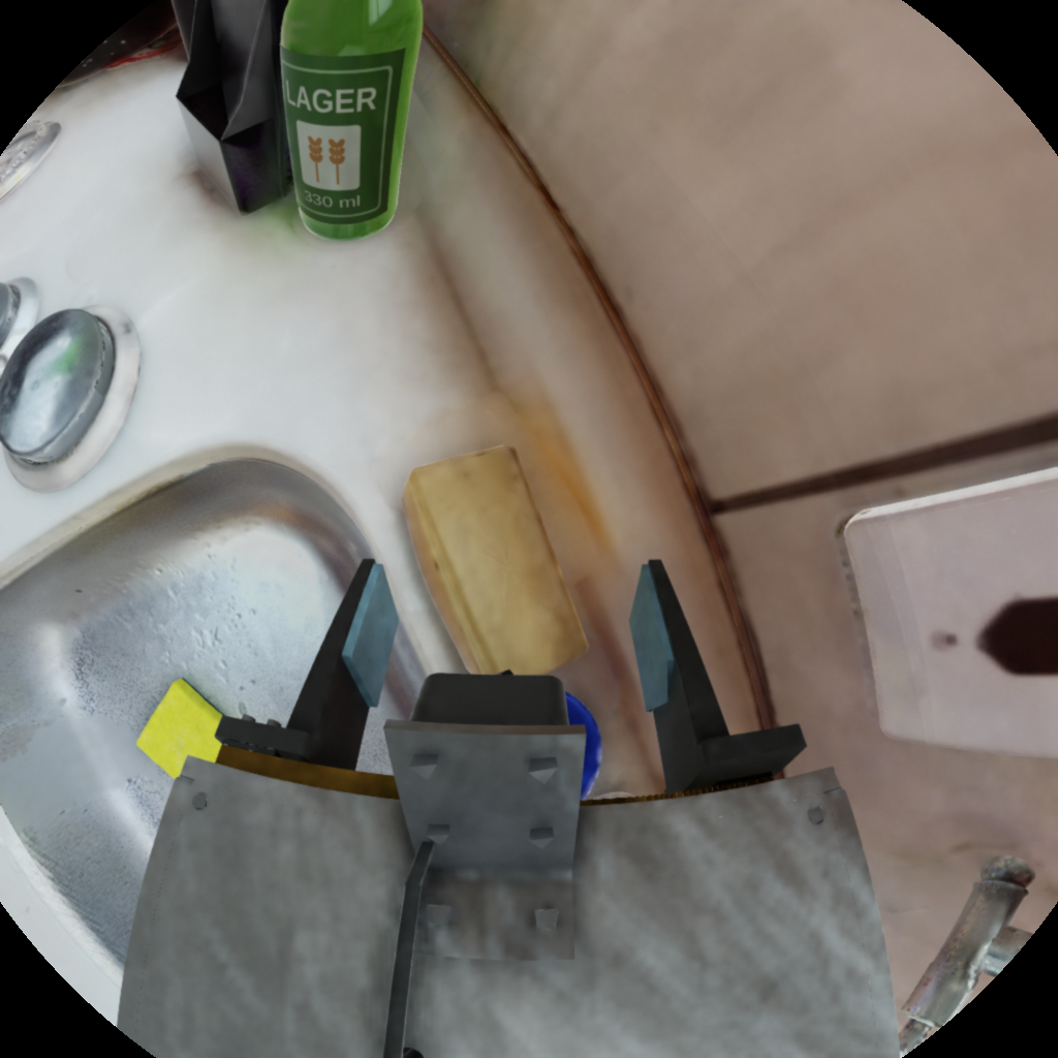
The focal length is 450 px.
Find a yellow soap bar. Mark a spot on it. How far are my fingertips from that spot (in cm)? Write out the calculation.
Where the fingertips would meet: pixel (511, 594), depth ≈ 14.9 cm
Yellow soap bar: pixel (488, 582), depth ≈ 16.6 cm
Forward = object depth - fingertip depth = 16.6 - 14.9 = 1.7 cm
Right of the fingertips ≈ -0.9 cm
Down from the fingertips ≈ -0.2 cm
Total distance = √(forward² + right² + down²) = √(1.7² + (-0.9)² + (-0.2)²) = 1.9 cm
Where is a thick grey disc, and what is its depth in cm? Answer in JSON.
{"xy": [66, 389], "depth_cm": 12.3}
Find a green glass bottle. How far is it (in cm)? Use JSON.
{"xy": [340, 101], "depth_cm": 10.7}
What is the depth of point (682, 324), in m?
0.142
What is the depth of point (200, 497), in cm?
21.1
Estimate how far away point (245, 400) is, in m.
0.180
